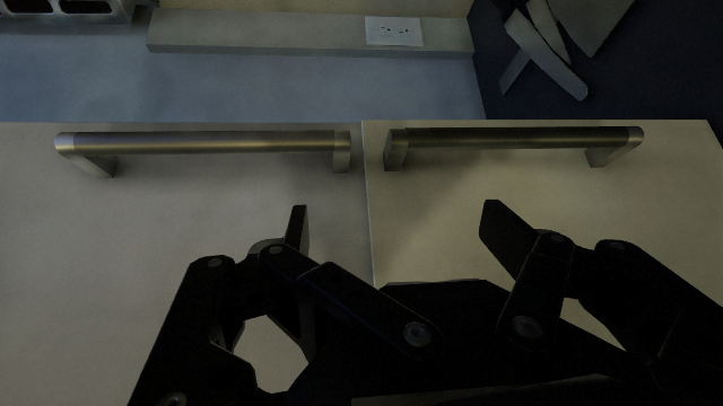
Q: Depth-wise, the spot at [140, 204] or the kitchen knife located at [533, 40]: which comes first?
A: spot at [140, 204]
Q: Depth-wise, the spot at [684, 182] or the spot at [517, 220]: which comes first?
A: spot at [517, 220]
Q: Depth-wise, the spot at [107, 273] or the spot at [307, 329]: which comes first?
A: spot at [307, 329]
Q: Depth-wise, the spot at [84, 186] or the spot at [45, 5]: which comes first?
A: spot at [84, 186]
